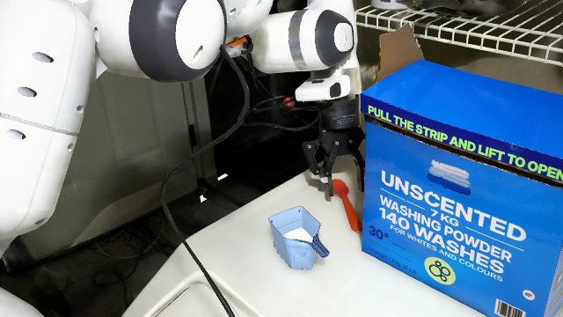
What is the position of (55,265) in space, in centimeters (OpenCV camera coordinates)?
(-93.8, 44.4, 228.2)

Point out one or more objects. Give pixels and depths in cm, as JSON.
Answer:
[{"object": "blue scoop", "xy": [301, 235], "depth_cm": 90.8}]

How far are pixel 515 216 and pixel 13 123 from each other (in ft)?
1.837

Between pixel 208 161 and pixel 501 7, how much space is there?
5.452 feet

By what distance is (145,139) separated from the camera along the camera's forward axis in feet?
7.108

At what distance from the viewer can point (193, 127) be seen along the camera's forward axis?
2.260 m

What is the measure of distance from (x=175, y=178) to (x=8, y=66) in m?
1.928

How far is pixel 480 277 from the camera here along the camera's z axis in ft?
2.466

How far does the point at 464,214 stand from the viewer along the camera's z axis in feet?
2.370

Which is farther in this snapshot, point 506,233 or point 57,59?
point 506,233

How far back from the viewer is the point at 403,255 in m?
0.843

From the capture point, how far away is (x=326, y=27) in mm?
824

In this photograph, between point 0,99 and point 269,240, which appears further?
point 269,240

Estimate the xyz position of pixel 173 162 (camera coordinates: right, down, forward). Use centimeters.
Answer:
(-44.9, 1.6, 228.8)

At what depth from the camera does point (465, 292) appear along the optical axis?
784 mm

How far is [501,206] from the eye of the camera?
0.678 m

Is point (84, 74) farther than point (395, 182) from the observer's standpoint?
No

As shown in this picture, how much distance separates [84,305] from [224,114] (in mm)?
980
